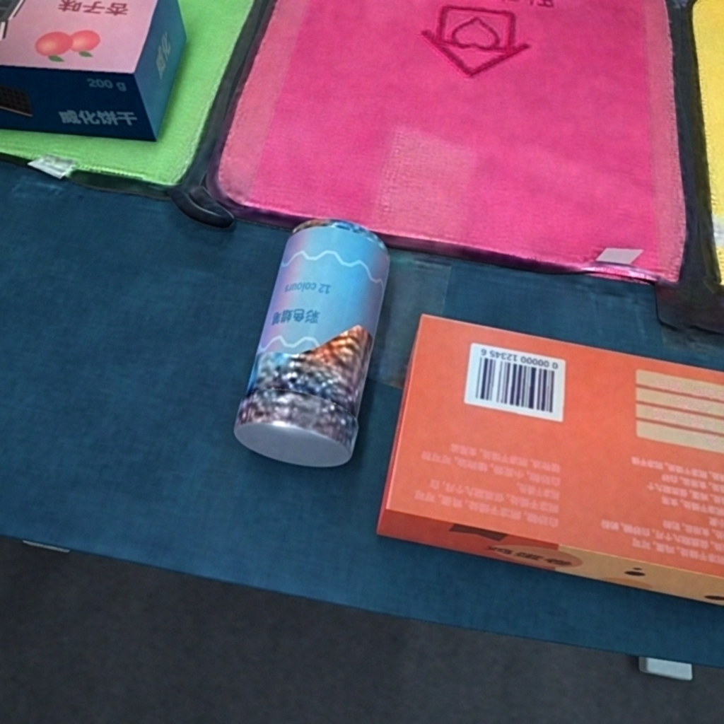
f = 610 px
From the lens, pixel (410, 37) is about 0.426 m away.
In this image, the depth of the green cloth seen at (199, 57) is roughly 0.412 m.
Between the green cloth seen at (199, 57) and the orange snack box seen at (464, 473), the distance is 0.337 m.
